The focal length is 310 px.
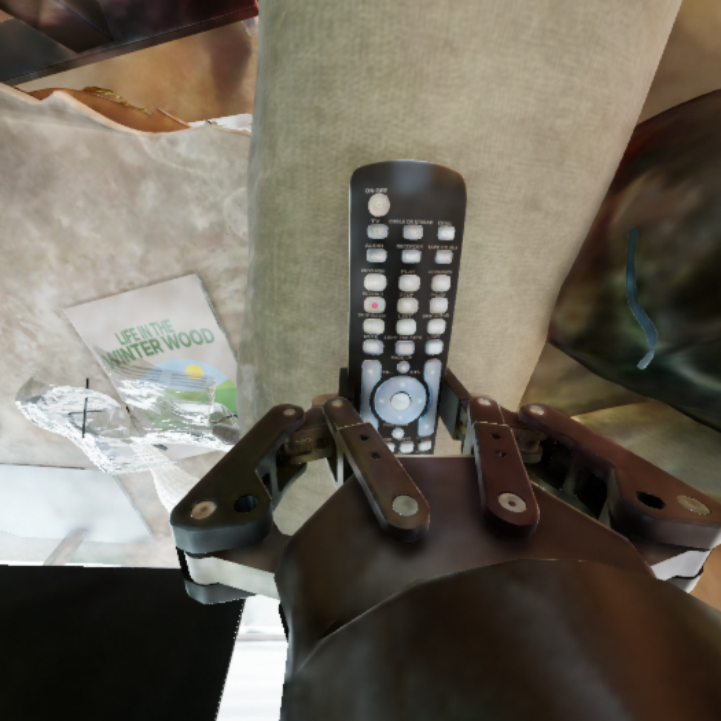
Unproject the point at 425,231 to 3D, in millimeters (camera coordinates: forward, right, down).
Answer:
(130, 26, -54)

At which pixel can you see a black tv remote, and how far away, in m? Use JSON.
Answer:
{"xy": [398, 350], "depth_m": 0.143}

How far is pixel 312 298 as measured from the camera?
0.215 meters

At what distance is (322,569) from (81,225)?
39.2 centimetres

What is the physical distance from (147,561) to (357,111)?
70.7 centimetres

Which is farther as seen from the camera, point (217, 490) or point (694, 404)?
point (694, 404)

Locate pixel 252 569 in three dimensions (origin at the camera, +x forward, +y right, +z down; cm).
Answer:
(7.2, -2.5, 4.8)

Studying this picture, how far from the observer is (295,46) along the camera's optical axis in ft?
0.536

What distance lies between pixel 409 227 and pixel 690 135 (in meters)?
0.212

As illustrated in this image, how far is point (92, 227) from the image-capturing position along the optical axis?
295 millimetres

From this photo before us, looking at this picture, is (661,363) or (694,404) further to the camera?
(694,404)

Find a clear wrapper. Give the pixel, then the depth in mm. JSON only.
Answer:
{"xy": [170, 390], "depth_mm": 318}

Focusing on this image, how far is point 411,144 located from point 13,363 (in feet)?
1.602

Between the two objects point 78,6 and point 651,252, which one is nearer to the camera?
point 651,252

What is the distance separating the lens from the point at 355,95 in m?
0.162

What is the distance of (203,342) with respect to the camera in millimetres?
354

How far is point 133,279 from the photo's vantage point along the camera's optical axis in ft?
1.050

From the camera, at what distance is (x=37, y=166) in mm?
269

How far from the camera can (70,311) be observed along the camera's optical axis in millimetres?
325

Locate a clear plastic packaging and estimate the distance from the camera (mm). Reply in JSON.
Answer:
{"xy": [110, 430], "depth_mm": 345}
